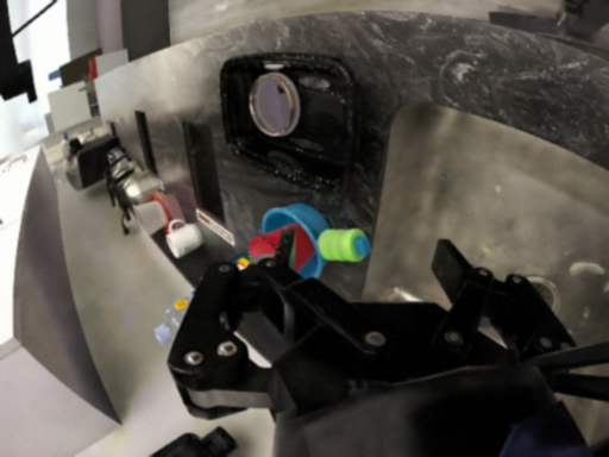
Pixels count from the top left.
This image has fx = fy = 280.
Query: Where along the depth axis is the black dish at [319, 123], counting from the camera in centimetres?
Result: 32.4 cm.
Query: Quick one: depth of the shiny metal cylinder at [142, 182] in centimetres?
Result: 87.4 cm.
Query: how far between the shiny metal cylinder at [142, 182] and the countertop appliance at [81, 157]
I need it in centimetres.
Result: 59.4 cm.
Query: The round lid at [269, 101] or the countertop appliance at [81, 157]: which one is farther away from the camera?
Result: The countertop appliance.
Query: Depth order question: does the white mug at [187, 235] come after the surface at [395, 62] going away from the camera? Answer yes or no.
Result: Yes.
